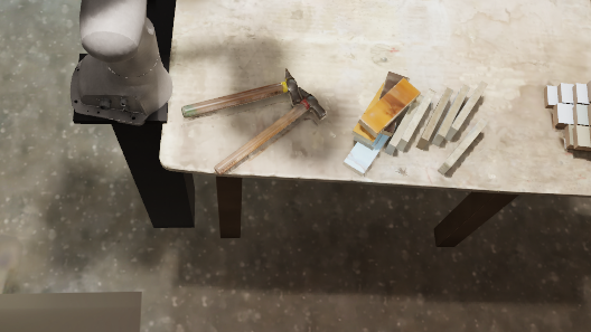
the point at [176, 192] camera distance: 6.1 ft
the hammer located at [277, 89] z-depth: 4.7 ft
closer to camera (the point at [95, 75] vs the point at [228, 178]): the point at [95, 75]
